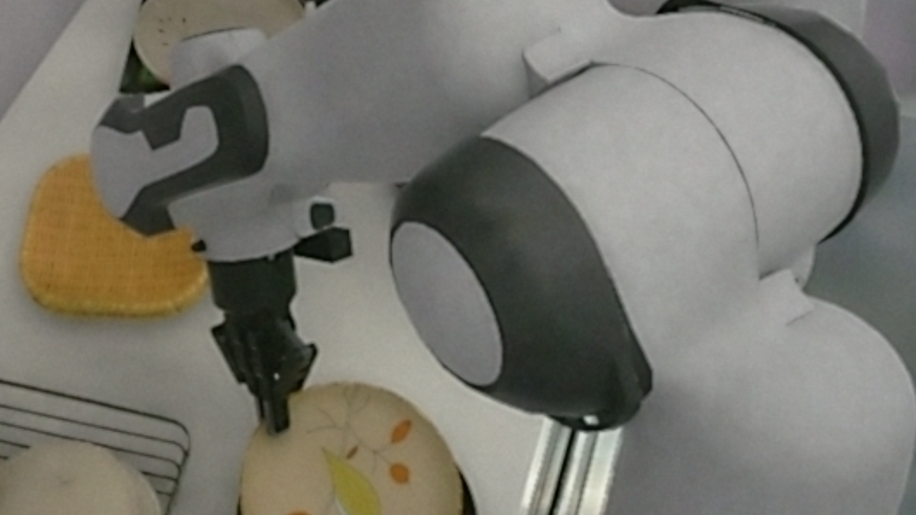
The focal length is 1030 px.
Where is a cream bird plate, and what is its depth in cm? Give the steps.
Location: (330, 512)
Edge pixels: (240, 495), (461, 495)
Span in the image = 461 - 240 = 221 px
Physical span ≈ 20.1 cm
Distance from the camera = focal length × physical span / span in the image = 1030 × 20.1 / 221 = 93.7 cm
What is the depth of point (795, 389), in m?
0.365
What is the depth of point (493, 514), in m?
0.992
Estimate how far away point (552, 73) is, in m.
0.409
